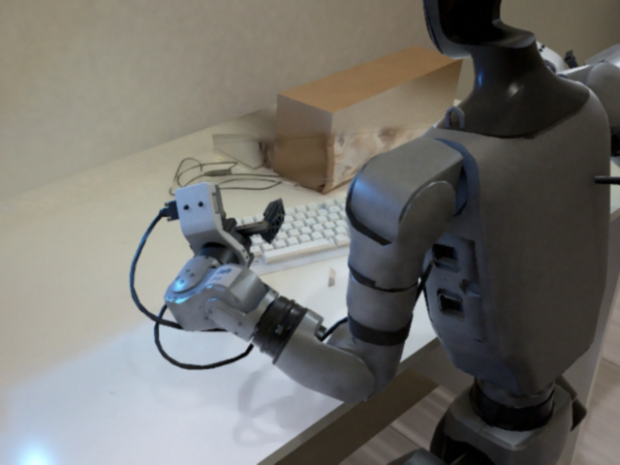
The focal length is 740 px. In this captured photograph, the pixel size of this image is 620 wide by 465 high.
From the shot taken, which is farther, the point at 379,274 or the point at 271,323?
the point at 271,323

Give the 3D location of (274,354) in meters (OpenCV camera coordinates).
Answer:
(-0.035, 0.121, 0.736)

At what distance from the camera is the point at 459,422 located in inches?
33.05

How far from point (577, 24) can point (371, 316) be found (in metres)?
2.03

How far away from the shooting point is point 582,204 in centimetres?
70.8

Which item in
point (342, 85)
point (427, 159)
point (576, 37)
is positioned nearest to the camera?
point (427, 159)

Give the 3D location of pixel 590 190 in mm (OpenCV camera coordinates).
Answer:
(269, -40, 712)

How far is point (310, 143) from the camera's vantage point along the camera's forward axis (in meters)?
1.20

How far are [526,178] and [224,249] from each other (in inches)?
13.55

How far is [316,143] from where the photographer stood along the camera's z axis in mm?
1189

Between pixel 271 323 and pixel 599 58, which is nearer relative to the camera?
pixel 271 323

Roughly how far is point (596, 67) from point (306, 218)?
0.49 metres

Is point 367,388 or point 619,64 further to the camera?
point 619,64

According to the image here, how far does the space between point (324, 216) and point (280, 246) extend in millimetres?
100

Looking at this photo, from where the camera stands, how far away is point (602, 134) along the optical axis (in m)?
0.71

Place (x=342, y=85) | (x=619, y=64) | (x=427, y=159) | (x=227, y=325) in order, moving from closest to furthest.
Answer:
(x=427, y=159) → (x=227, y=325) → (x=619, y=64) → (x=342, y=85)

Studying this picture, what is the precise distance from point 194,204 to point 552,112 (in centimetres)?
38.7

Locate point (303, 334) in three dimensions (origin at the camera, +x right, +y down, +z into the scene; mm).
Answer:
(-6, 100, 723)

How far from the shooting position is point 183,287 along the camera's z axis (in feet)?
2.52

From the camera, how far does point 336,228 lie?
3.592ft

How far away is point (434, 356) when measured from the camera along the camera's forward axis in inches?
75.03

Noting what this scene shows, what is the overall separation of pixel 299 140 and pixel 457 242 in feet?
1.87

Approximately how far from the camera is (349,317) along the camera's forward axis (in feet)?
2.27
